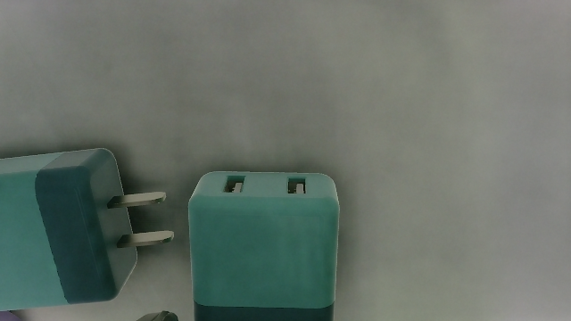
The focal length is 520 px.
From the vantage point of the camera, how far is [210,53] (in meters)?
0.151

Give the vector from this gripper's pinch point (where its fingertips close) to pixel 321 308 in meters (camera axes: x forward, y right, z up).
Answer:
(0.006, 0.013, -0.001)

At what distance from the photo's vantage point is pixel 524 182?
162mm

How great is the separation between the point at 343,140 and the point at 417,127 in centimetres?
2.3

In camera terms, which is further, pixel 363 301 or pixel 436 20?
pixel 363 301

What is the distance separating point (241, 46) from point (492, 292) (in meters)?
0.115

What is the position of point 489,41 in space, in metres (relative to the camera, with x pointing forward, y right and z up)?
(0.149, 0.058, 0.034)

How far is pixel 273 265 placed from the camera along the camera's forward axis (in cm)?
14.2

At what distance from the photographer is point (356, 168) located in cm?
16.1

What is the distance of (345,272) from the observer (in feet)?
0.567

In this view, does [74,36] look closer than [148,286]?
Yes

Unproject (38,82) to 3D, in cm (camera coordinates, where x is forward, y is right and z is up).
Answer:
(15.5, -7.3, 2.3)

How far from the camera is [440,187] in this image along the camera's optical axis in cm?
16.3

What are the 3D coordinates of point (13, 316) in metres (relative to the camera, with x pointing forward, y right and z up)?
(0.179, -0.094, -0.054)

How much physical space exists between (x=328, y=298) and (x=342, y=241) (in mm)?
27

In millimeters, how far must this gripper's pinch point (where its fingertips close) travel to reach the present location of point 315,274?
15

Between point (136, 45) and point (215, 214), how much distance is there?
55mm

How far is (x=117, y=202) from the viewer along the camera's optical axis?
0.148 metres

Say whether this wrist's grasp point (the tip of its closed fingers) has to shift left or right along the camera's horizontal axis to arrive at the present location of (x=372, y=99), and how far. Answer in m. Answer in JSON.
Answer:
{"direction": "right", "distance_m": 0.029}

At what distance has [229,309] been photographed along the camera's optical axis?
0.481 feet

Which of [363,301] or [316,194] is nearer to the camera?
[316,194]

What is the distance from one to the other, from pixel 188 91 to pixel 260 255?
0.053 metres

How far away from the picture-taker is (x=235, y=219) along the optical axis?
0.452ft

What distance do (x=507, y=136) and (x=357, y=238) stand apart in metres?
0.056
